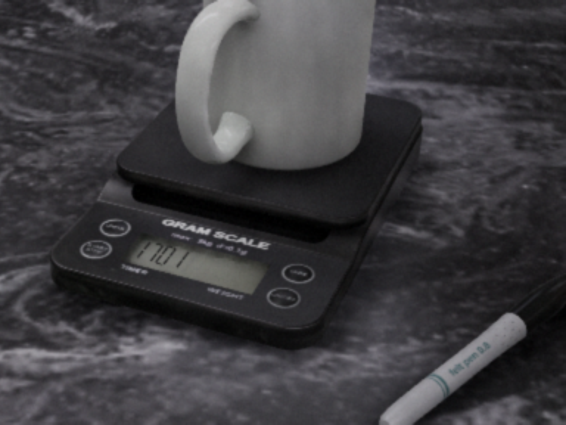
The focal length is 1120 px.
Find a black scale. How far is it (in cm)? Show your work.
Pixel: (193, 270)
Edges: (116, 162), (377, 234)
Apparent size = sqrt((377 - 116)^2 + (234 - 162)^2) = 271 px
Real size: about 13.0 cm
Distance from the camera = focal length * real size / apparent size = 1120 * 13.0 / 271 = 53.7 cm
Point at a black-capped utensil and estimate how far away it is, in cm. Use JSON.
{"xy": [541, 309], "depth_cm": 47.2}
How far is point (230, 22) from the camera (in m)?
0.479
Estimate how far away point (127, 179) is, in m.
0.540
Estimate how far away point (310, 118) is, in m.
0.518
